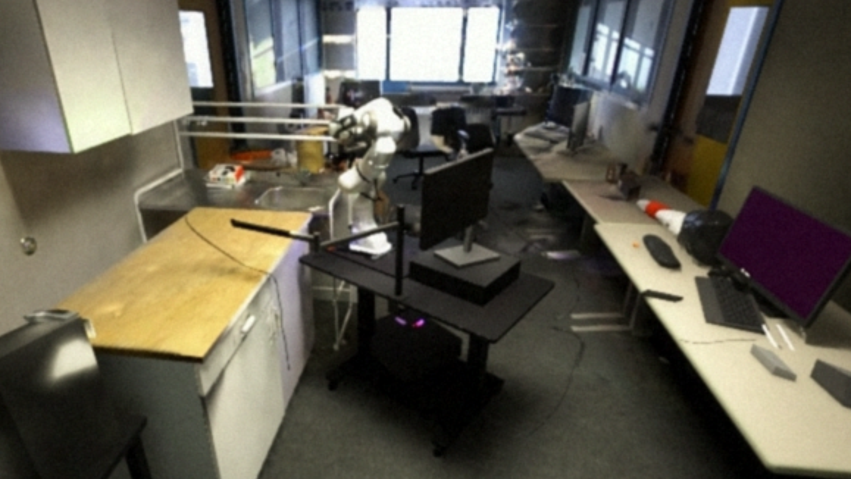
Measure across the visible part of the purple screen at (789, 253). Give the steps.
Physical span ~ 44.1 cm
Edge pixels: (759, 308), (812, 212)
Span in the image = sqrt((812 - 759)**2 + (308 - 212)**2) = 110 px
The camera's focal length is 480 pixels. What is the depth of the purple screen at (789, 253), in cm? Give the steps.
Depth = focal length * physical span / span in the image = 480 * 44.1 / 110 = 192.4 cm
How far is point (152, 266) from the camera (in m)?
1.949
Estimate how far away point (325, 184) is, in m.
3.002
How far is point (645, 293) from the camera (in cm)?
209.8
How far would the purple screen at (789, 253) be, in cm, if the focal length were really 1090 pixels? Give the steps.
Depth = focal length * physical span / span in the image = 1090 * 44.1 / 110 = 437.0 cm
